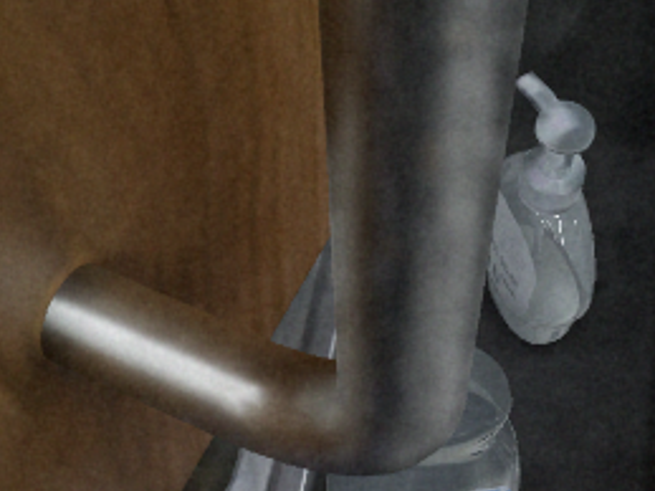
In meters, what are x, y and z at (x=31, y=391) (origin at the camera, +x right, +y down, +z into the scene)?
(-0.024, 0.012, 0.104)

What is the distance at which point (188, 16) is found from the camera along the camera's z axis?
0.105m

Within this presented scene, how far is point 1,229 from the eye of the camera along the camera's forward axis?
9.0 centimetres

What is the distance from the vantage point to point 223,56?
0.374 ft

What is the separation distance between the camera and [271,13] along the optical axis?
0.395 feet

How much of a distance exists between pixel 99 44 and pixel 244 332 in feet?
0.079

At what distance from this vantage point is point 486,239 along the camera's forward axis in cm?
6.6

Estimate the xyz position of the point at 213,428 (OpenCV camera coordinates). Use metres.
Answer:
(-0.009, 0.014, 0.098)

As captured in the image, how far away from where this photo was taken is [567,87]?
2.655ft

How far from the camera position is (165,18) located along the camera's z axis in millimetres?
101

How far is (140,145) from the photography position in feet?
0.346

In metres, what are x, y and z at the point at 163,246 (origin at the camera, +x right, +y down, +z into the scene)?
(-0.015, 0.000, 0.117)

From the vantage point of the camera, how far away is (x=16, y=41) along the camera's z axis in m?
0.083
